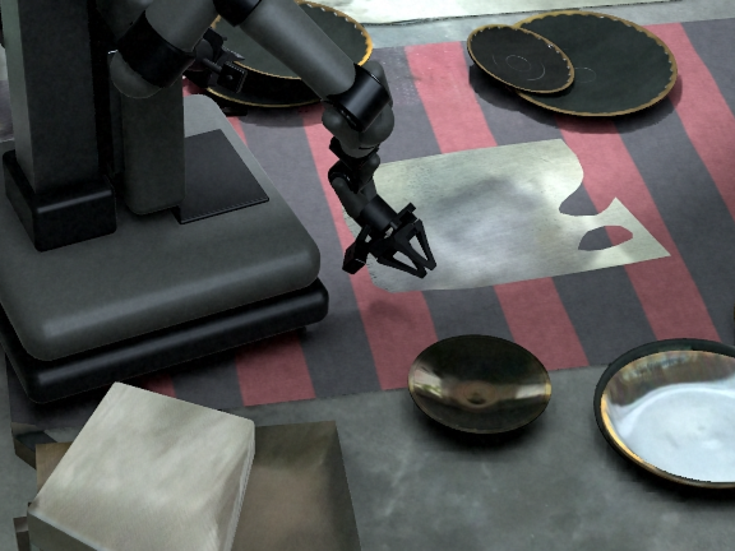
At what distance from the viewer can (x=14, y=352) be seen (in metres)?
2.89

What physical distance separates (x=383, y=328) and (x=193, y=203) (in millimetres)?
367

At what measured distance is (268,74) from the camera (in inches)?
136.11

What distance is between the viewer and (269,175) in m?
3.39

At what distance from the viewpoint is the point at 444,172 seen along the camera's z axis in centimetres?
341.1

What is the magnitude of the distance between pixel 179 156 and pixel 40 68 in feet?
0.89

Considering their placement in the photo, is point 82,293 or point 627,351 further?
point 627,351

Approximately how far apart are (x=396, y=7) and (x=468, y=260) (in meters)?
0.77

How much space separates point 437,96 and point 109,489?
4.769ft

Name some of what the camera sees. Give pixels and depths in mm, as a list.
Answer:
- black gold rimmed plate (609,72): 3660 mm
- shiny plate (731,404): 2979 mm
- small plate (462,387): 2962 mm

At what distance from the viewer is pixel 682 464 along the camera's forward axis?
112.79 inches

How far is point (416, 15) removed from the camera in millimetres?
3788

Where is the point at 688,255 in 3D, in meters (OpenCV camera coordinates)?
(0.539, -0.033, 3.267)

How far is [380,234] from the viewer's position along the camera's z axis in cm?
304.2

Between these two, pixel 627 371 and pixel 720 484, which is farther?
pixel 627 371

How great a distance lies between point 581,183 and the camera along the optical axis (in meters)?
3.41

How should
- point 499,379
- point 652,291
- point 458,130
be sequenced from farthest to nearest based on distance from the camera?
point 458,130 → point 652,291 → point 499,379

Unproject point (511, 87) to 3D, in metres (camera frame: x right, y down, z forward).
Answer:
(0.261, -0.342, 3.538)
